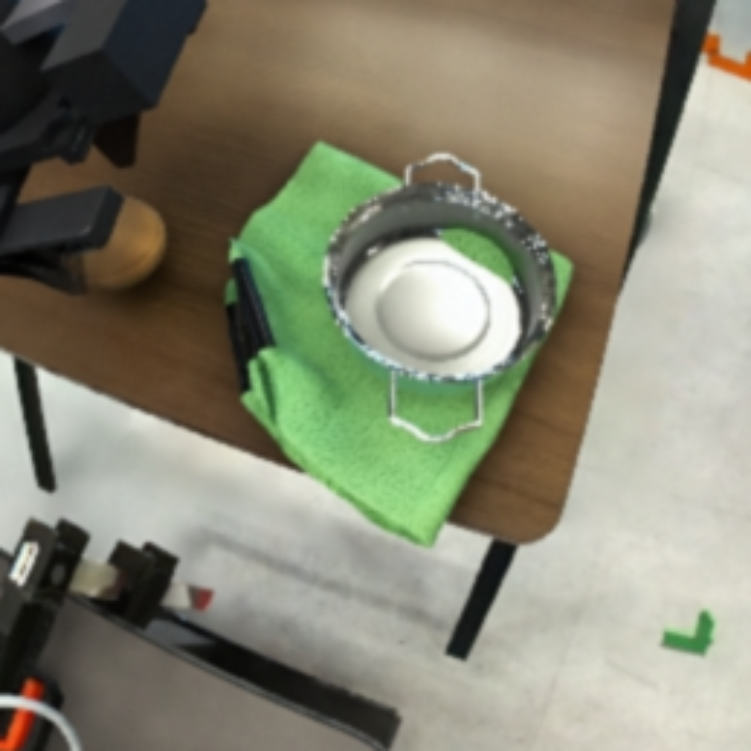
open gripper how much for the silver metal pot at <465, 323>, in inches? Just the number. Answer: 3.8
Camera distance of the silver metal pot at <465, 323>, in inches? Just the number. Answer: 12.9
